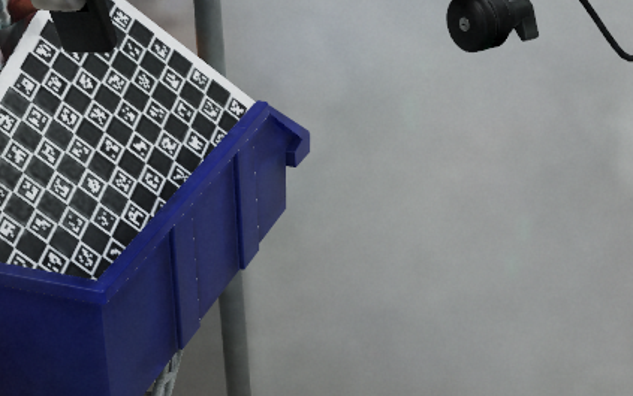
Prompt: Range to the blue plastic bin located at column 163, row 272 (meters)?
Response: approx. 1.25 m

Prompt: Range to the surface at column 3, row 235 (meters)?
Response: approx. 1.23 m

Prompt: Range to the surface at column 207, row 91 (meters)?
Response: approx. 1.43 m

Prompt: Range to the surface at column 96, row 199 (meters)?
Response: approx. 1.30 m

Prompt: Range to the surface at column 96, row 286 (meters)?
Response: approx. 1.15 m

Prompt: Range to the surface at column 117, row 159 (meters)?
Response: approx. 1.33 m

